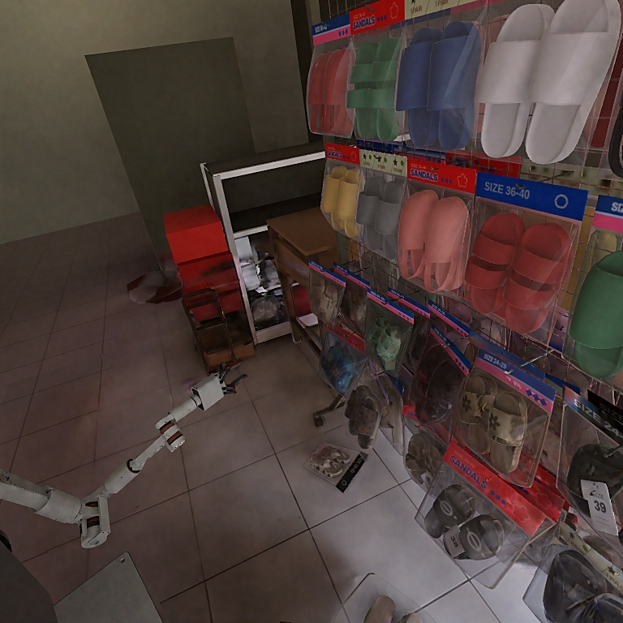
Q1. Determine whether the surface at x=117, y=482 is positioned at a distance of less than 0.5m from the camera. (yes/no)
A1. No

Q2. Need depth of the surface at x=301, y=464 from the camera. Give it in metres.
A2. 1.80

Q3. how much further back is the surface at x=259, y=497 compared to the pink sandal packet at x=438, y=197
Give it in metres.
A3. 0.80

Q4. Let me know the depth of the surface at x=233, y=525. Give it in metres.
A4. 1.60

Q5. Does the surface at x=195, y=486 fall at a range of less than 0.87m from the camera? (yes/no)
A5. No

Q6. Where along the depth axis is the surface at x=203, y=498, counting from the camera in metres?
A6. 1.72

